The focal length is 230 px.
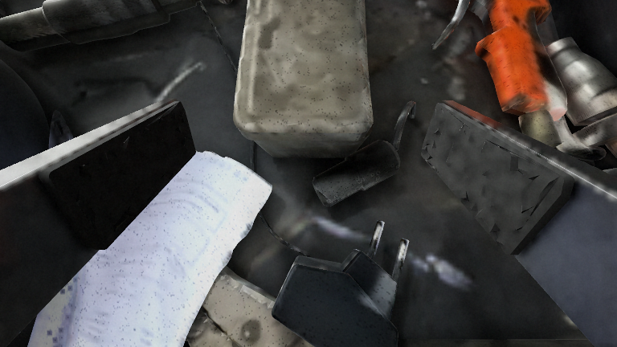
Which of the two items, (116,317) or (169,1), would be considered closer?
(116,317)

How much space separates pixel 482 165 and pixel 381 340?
3.68 inches

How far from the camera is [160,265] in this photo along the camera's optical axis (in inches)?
5.21

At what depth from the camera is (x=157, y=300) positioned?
0.13m

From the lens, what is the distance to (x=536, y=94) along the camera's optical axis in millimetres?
154

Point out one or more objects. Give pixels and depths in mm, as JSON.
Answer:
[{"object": "black charger", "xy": [365, 306], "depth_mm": 109}, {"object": "orange spray gun", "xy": [515, 41], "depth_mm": 161}]

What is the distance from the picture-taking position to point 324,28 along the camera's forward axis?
0.399 ft

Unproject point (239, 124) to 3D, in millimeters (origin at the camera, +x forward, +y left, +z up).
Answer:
(111, 34, 24)

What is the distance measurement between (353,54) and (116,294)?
0.618ft

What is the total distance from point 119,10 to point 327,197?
20.0 cm

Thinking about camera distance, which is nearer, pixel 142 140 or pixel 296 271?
pixel 142 140

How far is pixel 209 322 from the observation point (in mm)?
131

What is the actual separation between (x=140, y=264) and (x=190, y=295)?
1.39 inches

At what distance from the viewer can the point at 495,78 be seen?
172 mm

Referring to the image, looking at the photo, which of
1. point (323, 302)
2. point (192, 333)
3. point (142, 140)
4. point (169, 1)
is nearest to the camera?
point (142, 140)

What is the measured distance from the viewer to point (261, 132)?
111mm

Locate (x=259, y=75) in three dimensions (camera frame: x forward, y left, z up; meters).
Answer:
(0.115, 0.025, 0.050)

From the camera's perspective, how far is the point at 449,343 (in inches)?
5.22
